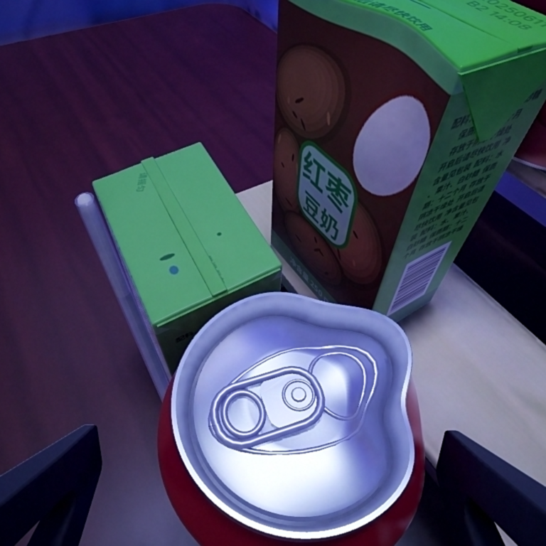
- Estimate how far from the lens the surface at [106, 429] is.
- 19.7 centimetres
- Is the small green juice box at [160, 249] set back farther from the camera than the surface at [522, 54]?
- yes
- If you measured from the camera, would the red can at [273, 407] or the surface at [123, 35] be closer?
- the red can at [273, 407]
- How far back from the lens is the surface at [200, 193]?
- 14.1 centimetres
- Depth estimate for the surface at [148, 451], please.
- 19.1 centimetres
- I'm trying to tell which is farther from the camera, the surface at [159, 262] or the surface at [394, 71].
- the surface at [159, 262]
